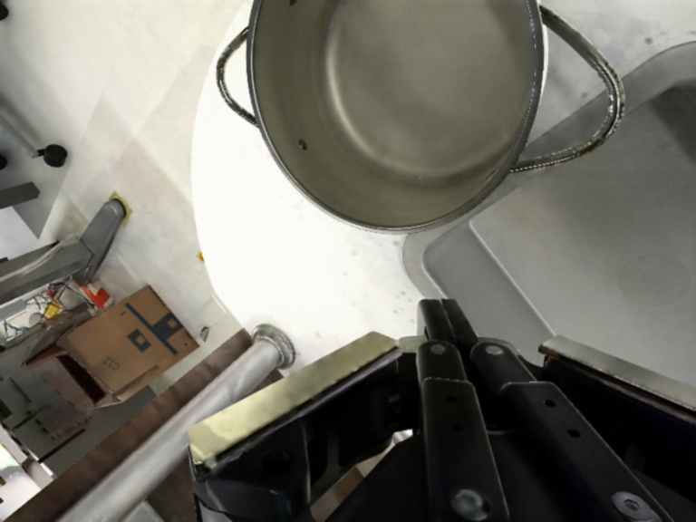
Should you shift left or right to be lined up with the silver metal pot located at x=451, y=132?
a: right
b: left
a
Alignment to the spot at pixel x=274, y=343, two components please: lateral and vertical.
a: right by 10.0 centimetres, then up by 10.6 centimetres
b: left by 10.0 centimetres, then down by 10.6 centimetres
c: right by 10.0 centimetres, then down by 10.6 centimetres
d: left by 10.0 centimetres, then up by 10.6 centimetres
b
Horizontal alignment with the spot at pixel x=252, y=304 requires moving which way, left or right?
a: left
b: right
a
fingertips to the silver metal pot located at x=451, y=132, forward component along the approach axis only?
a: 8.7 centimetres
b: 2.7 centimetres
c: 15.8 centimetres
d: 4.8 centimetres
a
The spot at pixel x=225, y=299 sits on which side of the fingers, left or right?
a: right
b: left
b
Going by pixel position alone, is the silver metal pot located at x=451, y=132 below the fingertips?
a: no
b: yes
a
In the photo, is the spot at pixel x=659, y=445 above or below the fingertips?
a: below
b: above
a
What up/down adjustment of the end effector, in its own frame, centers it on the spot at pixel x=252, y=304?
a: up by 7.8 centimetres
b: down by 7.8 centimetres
b
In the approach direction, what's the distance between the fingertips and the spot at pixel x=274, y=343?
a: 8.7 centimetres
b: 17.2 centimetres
b
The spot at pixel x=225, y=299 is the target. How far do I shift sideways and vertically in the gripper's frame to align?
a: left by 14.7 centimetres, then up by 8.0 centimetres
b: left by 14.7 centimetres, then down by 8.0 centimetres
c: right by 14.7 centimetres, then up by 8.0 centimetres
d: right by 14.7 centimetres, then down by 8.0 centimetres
b
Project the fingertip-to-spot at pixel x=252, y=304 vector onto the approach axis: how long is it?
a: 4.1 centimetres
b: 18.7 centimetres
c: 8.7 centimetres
b
